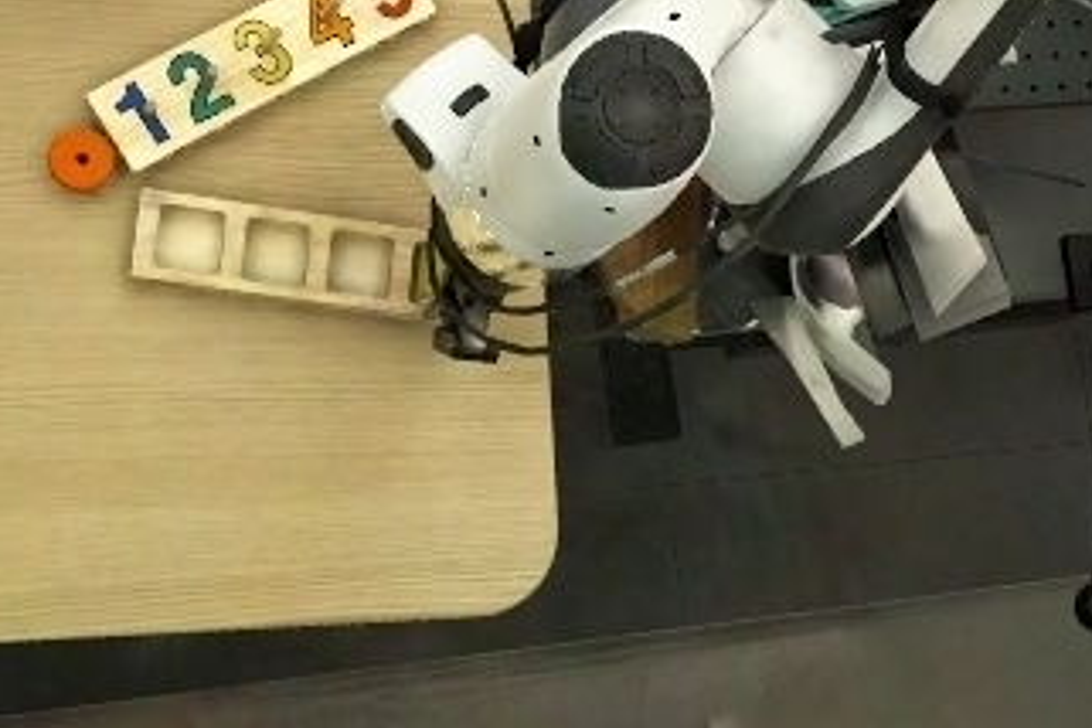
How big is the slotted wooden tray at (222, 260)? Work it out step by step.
True span ≈ 16.7 cm
Edges: (136, 234), (417, 274)
Span in pixels = √((417 − 136)² + (274 − 234)²) = 284 px
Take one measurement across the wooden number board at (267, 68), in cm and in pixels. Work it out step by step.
True span ≈ 5.4 cm
Edges: (241, 17), (282, 97)
Span in pixels = √((282 − 241)² + (97 − 17)²) = 90 px
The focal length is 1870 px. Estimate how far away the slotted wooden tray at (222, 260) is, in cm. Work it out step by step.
Distance from the camera = focal length × true span / span in pixels = 1870 × 16.7 / 284 = 110.0 cm
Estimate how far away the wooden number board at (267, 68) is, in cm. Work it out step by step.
Distance from the camera = focal length × true span / span in pixels = 1870 × 5.4 / 90 = 112.2 cm
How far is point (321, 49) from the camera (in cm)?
114.6
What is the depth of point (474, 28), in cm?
119.4
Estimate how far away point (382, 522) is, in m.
1.12
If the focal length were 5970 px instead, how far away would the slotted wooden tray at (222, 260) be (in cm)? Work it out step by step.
Distance from the camera = focal length × true span / span in pixels = 5970 × 16.7 / 284 = 351.1 cm
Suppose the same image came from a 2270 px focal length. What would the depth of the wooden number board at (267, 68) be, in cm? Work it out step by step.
Distance from the camera = focal length × true span / span in pixels = 2270 × 5.4 / 90 = 136.2 cm
